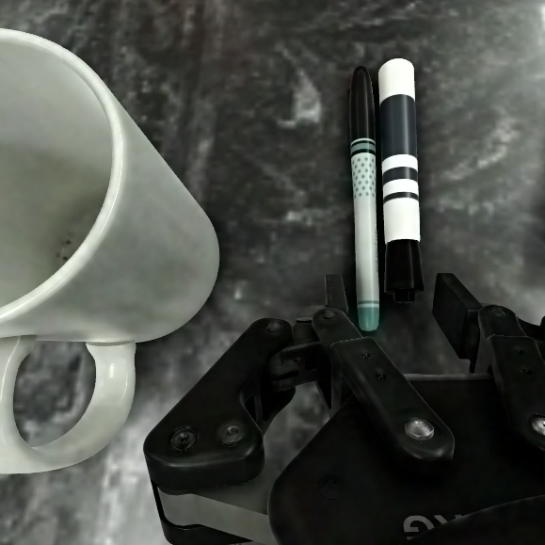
Q: Is the marker located at (405, 200) small enough across to fit a 30 millimeters opening? Reply YES or NO.
A: YES
Q: Please tell me the depth of the marker located at (405, 200) as seen from the camera.
A: 174 millimeters
Q: What distance is the white marker located at (365, 292) from the camera at?
A: 173 millimeters
